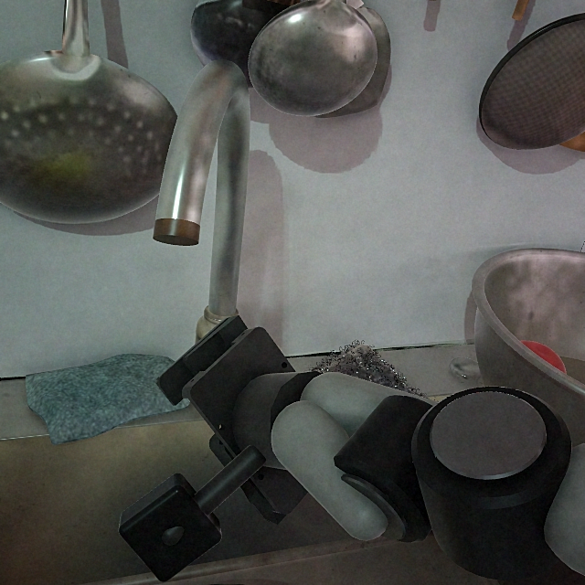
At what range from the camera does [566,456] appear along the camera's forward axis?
0.865ft

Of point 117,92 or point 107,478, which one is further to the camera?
point 107,478

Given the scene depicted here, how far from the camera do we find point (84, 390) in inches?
23.17

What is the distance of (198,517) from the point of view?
1.205ft

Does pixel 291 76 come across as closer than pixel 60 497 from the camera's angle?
Yes

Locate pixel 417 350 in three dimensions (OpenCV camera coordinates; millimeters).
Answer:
(134, 62, 730)

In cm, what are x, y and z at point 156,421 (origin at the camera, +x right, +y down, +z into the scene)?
(-11.7, 11.1, 58.4)

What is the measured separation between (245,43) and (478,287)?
29.8 centimetres

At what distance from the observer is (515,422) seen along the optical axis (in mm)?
276

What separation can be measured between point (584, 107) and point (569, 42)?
5.9 cm

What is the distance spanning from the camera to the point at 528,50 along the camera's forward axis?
1.778 feet

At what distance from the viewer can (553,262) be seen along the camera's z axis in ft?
2.385

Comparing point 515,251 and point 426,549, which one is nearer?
point 515,251

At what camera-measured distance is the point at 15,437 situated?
54.7cm

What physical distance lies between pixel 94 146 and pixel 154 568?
27.1 cm

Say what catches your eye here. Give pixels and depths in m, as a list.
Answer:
- hanging steel soup ladle (331, 71): 0.462 m
- blue sponge (104, 395): 0.586 m
- silver tap (202, 111): 0.363 m

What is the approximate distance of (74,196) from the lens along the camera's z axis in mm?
493

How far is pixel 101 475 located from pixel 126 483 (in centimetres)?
2.4
